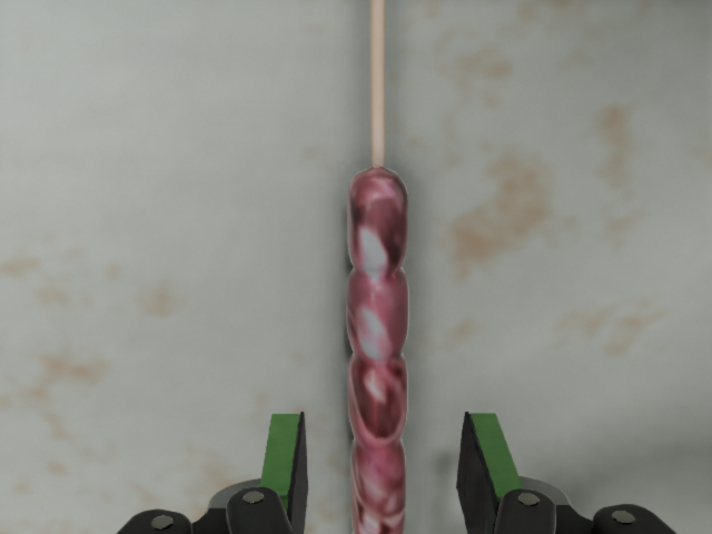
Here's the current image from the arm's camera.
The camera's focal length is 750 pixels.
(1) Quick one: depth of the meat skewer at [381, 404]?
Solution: 226 millimeters.
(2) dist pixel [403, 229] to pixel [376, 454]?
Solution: 71 millimeters.
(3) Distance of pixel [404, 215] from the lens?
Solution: 213 millimeters.
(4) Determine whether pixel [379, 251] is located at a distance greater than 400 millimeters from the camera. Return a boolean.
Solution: False
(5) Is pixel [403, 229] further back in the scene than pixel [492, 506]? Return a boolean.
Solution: True
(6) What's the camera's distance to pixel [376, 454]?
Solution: 233 millimeters.
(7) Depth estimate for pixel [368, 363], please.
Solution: 224 millimeters.
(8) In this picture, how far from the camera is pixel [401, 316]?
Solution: 223 millimeters.
